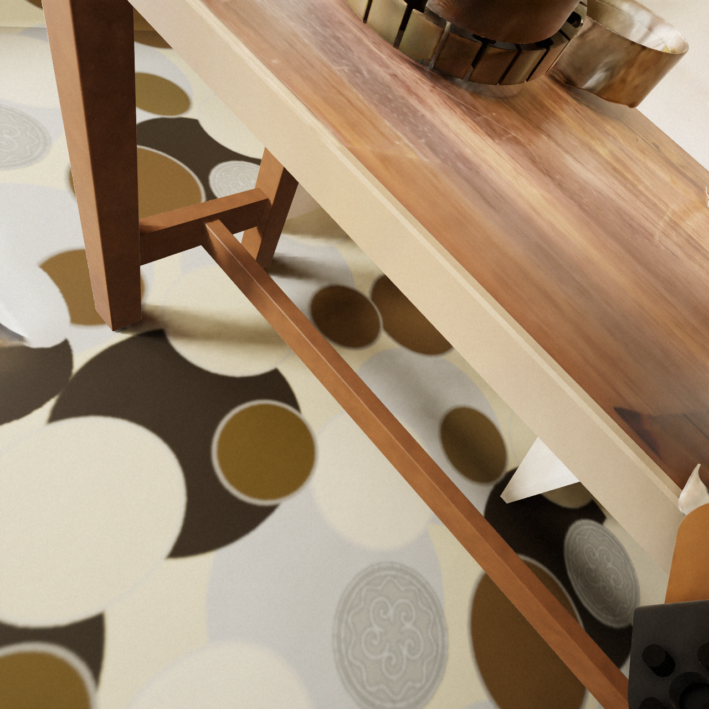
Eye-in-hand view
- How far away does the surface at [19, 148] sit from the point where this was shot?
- approximately 61.9 cm
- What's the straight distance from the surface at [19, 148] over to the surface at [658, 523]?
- approximately 86.0 cm
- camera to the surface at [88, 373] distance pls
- approximately 49.8 cm
